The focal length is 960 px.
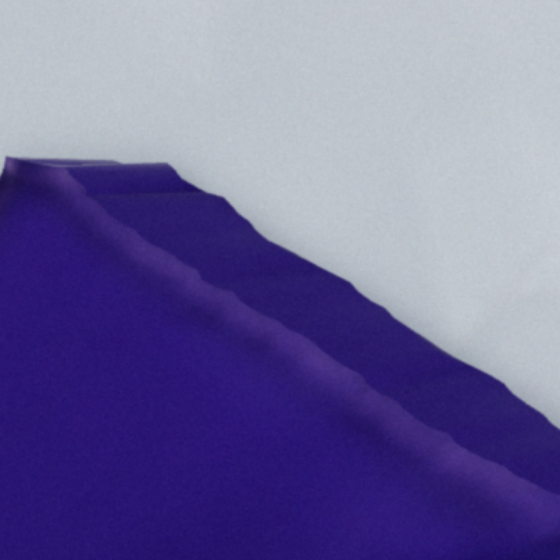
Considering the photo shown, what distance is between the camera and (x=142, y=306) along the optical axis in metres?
0.21

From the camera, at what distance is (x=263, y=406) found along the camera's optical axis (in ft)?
0.64

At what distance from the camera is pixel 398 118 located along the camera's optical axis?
0.26 metres

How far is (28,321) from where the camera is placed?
0.21 m

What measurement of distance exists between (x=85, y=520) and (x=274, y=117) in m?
0.12

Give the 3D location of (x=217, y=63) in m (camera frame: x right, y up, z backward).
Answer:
(-0.017, 0.061, -0.274)

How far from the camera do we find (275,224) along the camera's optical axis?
0.805ft

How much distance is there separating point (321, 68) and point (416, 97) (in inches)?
1.11

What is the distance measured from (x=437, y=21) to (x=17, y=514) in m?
0.18

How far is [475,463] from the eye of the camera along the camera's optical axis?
0.593ft

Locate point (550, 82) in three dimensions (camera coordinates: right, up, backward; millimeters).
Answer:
(76, 55, -264)

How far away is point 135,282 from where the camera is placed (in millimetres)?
212

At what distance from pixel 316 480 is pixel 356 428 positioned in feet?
0.04

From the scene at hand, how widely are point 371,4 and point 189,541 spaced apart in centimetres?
17.1

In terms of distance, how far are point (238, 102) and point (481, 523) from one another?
0.14m

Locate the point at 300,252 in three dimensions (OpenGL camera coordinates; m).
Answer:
(0.005, 0.007, -0.241)

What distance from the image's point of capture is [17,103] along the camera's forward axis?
27.0cm

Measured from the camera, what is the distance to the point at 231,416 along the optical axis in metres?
0.19
